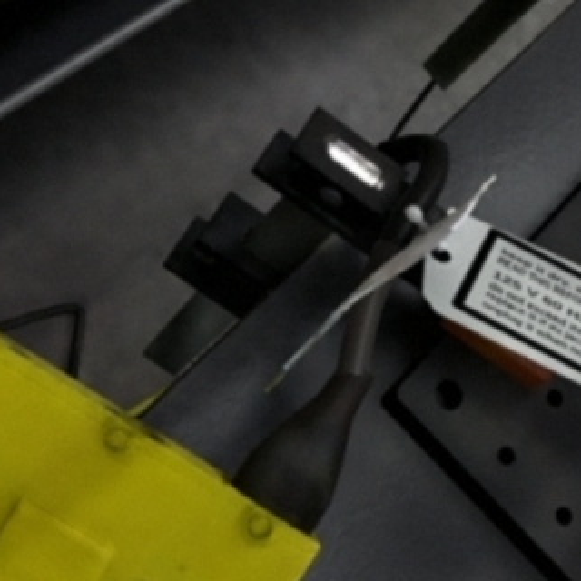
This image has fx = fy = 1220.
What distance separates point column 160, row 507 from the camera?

11.4 inches.

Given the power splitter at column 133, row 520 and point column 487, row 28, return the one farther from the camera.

Point column 487, row 28.

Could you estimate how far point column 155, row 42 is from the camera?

49.9 inches.

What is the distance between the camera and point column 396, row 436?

14.2 inches.

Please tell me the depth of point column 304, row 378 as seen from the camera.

14.0 inches.

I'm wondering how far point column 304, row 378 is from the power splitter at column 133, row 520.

3.3 inches.

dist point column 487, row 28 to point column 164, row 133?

27.0 inches.

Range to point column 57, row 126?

47.7 inches.

